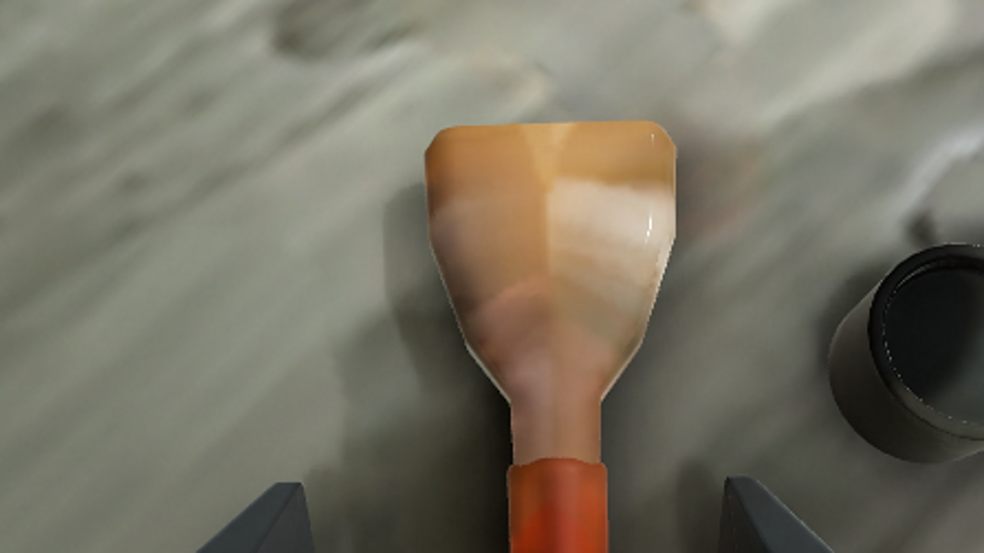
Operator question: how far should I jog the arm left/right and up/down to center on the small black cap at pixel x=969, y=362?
Right 5.5 centimeters; up 1.0 centimeters.
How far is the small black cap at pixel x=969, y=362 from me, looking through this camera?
11.9 centimeters.
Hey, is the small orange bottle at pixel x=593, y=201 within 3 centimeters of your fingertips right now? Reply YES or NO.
NO.
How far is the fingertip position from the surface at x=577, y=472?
1.2 centimeters.
